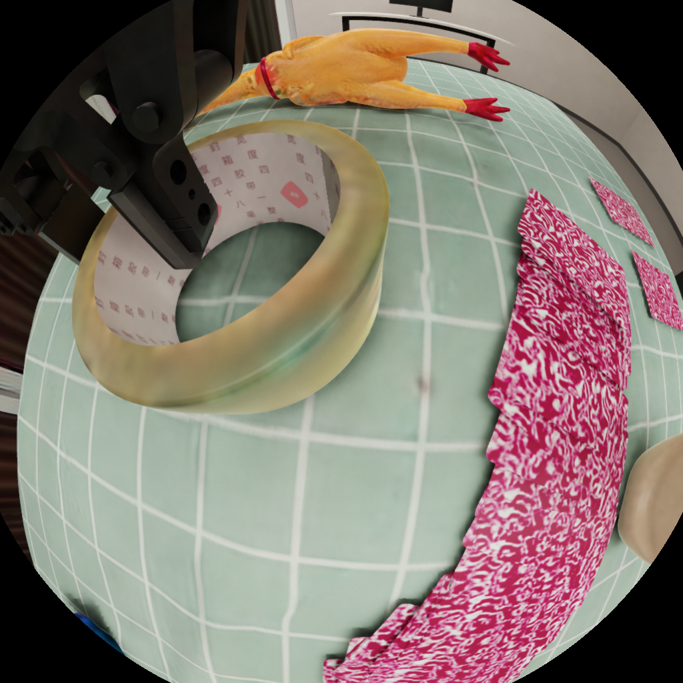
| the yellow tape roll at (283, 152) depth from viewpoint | 72 millimeters |
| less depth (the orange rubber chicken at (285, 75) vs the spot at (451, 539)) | the spot at (451, 539) |
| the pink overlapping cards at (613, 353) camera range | 83 millimeters |
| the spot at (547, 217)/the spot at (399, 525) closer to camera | the spot at (399, 525) |
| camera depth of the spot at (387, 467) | 81 millimeters |
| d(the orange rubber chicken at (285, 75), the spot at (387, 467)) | 255 millimeters |
